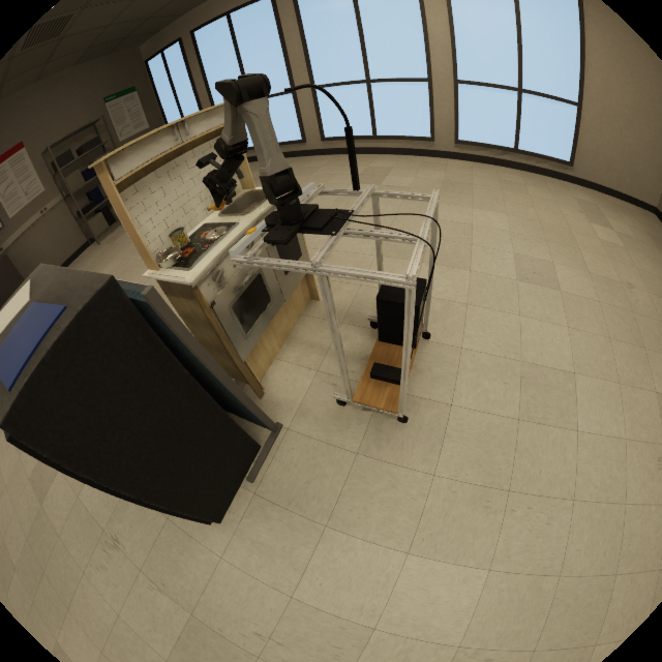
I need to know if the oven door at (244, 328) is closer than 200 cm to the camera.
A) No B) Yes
B)
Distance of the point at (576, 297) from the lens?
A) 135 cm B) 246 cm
A)
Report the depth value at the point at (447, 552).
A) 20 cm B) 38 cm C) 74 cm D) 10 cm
C)
